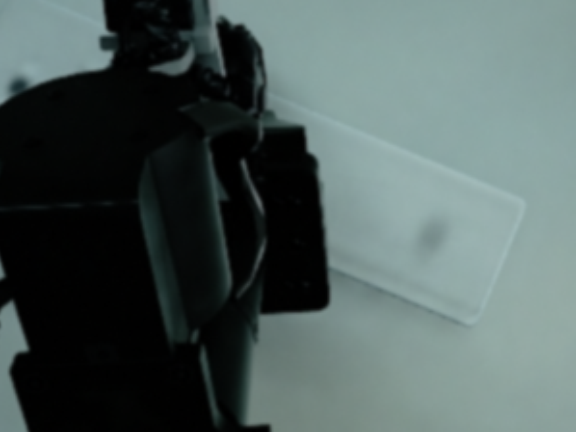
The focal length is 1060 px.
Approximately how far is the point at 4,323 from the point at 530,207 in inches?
10.80

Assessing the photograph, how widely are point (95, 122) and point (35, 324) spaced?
55 mm

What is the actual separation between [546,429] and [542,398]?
1.5cm

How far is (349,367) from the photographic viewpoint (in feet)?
1.744

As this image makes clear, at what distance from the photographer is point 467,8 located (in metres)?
0.572

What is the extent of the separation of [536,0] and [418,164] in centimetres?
11.1

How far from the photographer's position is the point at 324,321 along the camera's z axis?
539 millimetres

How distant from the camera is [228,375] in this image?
0.324m

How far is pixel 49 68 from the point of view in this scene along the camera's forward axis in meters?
0.585

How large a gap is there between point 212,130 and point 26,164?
47 millimetres

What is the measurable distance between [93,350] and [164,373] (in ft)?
0.062

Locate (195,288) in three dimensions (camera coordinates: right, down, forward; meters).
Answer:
(-0.025, 0.020, 0.297)

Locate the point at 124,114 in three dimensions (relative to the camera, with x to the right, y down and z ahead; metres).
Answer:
(-0.042, -0.026, 0.289)

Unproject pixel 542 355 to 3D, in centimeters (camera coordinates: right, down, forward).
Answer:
(12.8, 7.0, 52.3)

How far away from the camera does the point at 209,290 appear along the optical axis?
0.989 ft

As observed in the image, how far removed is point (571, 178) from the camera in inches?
21.40

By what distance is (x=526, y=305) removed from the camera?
53.0cm

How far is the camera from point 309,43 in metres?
0.576
